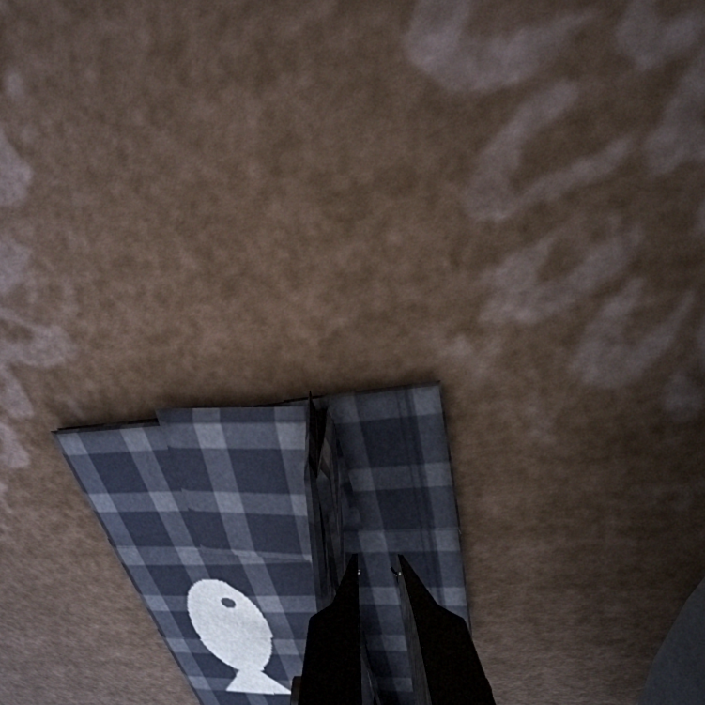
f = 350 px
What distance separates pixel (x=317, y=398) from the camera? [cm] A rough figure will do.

Roughly 16 cm from the viewpoint.

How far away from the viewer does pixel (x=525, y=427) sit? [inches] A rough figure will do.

Roughly 6 in from the viewpoint.

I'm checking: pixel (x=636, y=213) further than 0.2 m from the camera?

no

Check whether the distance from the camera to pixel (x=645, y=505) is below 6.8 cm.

no

